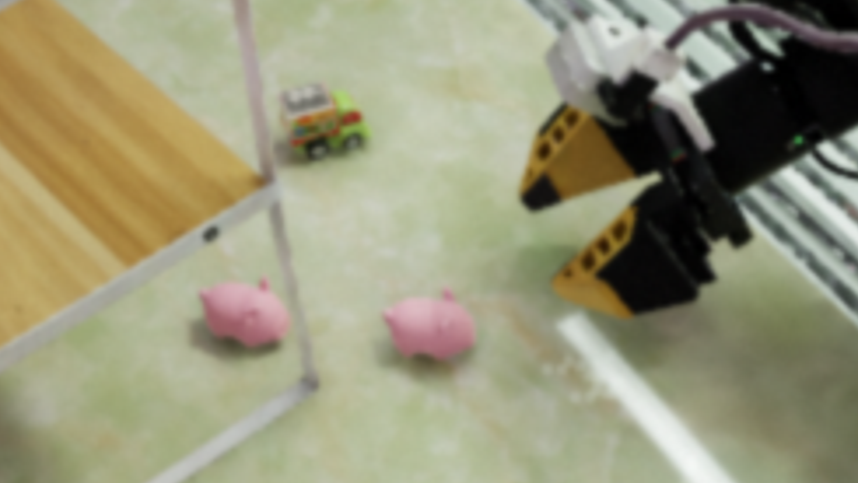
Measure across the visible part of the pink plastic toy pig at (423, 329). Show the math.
True size ≈ 4.4 cm
Endpoints: (392, 342), (469, 311)
Size in the image = sqrt((469 - 392)^2 + (342 - 311)^2) = 83 px
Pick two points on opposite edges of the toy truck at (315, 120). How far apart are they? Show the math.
True size ≈ 4.5 cm
Endpoints: (287, 129), (357, 108)
Size in the image = sqrt((357 - 287)^2 + (129 - 108)^2) = 73 px
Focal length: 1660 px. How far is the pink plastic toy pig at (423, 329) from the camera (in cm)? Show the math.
Distance from the camera = focal length * true size / size in the image = 1660 * 4.4 / 83 = 88.0 cm
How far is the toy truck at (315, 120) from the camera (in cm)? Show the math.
Distance from the camera = focal length * true size / size in the image = 1660 * 4.5 / 73 = 102.3 cm
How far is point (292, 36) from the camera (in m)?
1.081
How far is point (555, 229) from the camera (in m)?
0.951
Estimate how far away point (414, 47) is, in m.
1.064
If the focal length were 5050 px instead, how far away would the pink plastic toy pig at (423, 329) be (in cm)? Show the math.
Distance from the camera = focal length * true size / size in the image = 5050 * 4.4 / 83 = 267.7 cm
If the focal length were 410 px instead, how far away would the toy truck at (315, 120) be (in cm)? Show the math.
Distance from the camera = focal length * true size / size in the image = 410 * 4.5 / 73 = 25.3 cm
